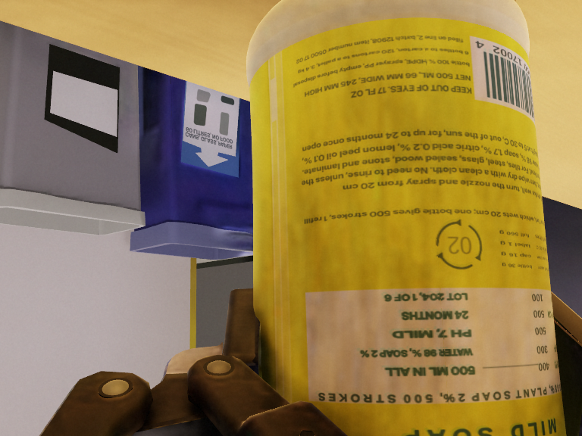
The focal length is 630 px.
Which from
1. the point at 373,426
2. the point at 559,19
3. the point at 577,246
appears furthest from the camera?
the point at 577,246

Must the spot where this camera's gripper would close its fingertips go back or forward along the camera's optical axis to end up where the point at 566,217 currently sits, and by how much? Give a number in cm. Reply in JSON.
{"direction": "forward", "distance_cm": 50.4}

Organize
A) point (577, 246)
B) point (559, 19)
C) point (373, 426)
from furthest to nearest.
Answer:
point (577, 246) > point (559, 19) > point (373, 426)

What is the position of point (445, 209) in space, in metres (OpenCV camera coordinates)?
(0.029, -0.002, 0.122)

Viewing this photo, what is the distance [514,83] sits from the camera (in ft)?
0.446

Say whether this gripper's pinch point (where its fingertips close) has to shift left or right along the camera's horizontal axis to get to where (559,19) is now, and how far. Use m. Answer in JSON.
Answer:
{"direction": "right", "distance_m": 0.059}

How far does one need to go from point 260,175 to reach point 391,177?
0.112 feet

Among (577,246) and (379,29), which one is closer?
(379,29)

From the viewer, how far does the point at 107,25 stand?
0.195 meters

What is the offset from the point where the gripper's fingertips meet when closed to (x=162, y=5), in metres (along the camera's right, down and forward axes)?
(-0.062, -0.087, 0.014)

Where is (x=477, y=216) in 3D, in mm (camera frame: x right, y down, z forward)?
(36, 0, 123)

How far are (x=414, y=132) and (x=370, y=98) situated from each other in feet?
0.036

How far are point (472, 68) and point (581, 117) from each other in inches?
7.53

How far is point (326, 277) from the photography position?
0.124 meters

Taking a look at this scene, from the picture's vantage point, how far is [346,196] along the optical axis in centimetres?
12.5

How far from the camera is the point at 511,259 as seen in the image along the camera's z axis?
125 millimetres

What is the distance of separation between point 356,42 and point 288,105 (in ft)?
0.063

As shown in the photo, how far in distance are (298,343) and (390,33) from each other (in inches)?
2.54

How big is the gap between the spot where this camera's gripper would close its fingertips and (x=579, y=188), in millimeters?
317

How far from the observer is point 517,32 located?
0.461ft

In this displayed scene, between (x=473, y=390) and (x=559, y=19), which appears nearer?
(x=473, y=390)

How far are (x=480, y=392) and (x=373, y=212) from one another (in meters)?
0.038

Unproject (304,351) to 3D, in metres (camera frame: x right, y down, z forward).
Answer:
(0.003, 0.026, 0.125)

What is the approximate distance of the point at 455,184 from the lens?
12.3 centimetres

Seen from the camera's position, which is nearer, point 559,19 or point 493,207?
point 493,207

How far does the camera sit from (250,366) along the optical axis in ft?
0.413

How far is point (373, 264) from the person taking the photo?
12.1 centimetres
